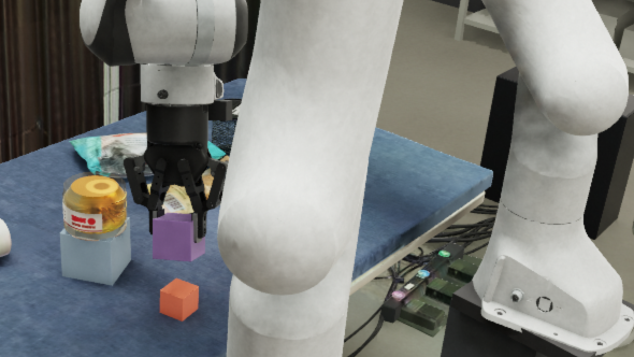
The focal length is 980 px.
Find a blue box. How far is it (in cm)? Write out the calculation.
Location: (105, 259)
Edges: (61, 253), (130, 251)
Apparent span = √((130 − 61)² + (253 − 251)²) = 69 px
Real span ≈ 9.6 cm
Distance = focal length × real span / apparent span = 980 × 9.6 / 69 = 136.3 cm
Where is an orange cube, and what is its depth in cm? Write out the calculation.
Location: (184, 302)
Edges: (160, 292), (197, 306)
Apparent span = √((197 − 160)² + (306 − 292)²) = 40 px
Real span ≈ 5.3 cm
Distance = focal length × real span / apparent span = 980 × 5.3 / 40 = 129.8 cm
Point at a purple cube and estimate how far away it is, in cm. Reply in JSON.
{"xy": [177, 227], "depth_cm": 120.5}
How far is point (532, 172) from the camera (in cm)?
122.2
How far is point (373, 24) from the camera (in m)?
0.733
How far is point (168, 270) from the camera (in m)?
1.344
